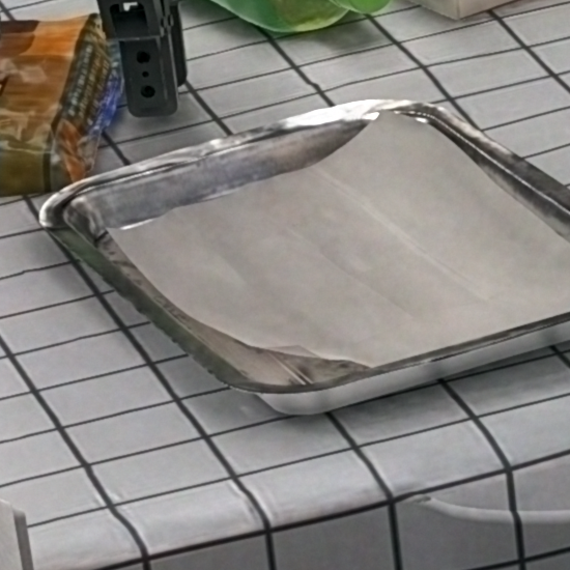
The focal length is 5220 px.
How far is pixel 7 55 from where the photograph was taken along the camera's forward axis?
231.1cm

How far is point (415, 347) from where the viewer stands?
200.7 cm

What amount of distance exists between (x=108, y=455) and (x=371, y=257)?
0.591 ft

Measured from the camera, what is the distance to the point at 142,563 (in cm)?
190.8

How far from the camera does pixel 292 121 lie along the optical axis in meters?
2.203

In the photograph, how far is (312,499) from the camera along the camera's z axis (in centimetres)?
192.7

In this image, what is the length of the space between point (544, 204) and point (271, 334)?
5.24 inches

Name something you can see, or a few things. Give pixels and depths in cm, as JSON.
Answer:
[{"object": "white sheet", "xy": [396, 249], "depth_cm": 210.7}]

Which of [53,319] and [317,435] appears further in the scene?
[53,319]

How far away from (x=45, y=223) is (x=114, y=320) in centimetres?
7.0

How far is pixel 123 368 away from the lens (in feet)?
6.710

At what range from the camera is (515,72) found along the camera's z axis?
227.9 cm

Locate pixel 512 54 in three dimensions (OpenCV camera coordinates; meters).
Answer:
(0.100, -0.101, 2.298)

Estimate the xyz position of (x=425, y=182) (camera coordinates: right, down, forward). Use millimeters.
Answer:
(57, -42, 2136)

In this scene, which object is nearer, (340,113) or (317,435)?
(317,435)

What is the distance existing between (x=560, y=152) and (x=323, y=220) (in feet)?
0.380

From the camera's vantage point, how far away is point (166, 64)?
7.400ft
